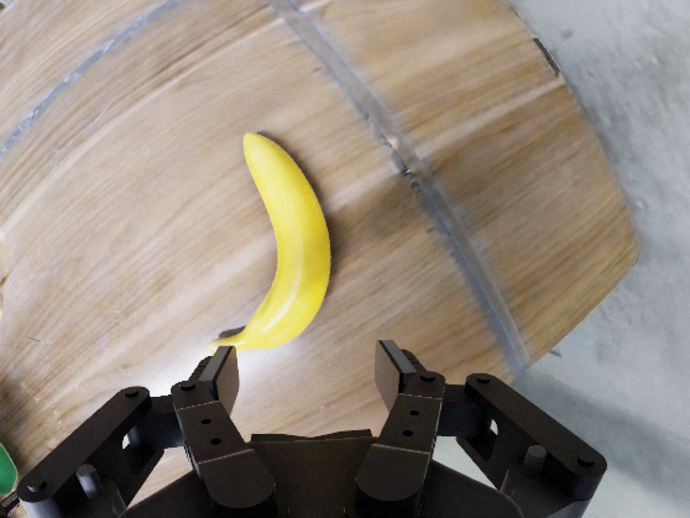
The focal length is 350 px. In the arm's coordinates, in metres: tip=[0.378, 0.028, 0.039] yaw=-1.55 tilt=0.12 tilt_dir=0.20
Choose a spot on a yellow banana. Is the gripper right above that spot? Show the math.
Yellow banana: at (301, 210)
Where the gripper would land: (306, 323)
Gap right in the image: about -0.001 m
Gap up in the image: about 0.079 m
Image right, in the arm's axes = (cos(yaw), sin(yaw)) = (cos(-1.55), sin(-1.55)) = (0.021, -1.000)
Image up, in the arm's axes = (-sin(yaw), cos(yaw)) = (1.000, 0.021)
Move = gap right * image right + gap up * image up = -0.001 * (0.021, -1.000) + 0.079 * (1.000, 0.021) = (0.079, 0.003) m
Target = tip + move = (0.378, 0.028) + (0.079, 0.003) = (0.457, 0.031) m
Length of the move = sqrt(0.079^2 + 0.003^2) = 0.079 m
Lined up (within 0.02 m)? 0.079 >= 0.02, so no
